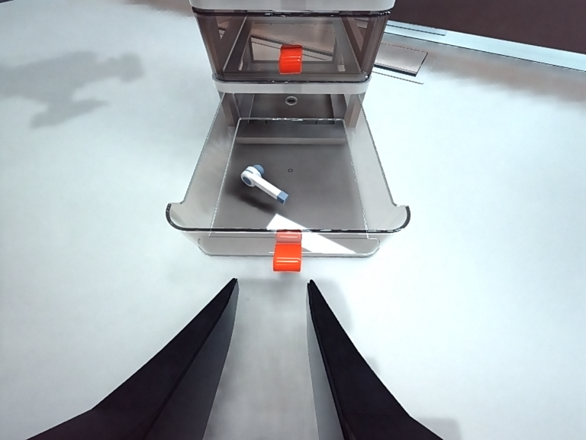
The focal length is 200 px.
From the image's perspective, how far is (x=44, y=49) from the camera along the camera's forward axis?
1.073 feet

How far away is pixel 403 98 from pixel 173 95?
289mm

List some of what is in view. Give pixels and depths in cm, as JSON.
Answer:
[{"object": "white wireless earphone", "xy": [251, 174], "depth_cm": 15.7}, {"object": "hatch cover", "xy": [414, 62], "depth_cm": 30.7}]

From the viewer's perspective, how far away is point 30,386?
108 mm

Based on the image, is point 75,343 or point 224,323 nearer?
point 224,323

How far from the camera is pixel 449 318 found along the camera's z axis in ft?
0.413

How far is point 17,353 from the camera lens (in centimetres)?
11.5

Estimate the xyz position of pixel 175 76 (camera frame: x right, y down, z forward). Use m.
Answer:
(-0.162, -0.198, 0.283)

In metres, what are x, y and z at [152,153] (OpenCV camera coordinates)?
(-0.138, -0.065, 0.201)

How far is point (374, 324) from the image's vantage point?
0.124m

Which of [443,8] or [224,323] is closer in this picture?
[224,323]

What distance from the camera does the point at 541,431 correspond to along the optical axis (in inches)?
3.94

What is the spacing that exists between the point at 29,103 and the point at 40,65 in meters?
0.112

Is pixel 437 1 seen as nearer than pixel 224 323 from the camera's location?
No

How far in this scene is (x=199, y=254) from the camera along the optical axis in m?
0.147

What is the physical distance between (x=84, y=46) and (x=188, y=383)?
1.728 feet

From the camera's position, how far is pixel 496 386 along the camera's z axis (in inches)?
4.29

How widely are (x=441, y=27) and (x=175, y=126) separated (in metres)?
0.429
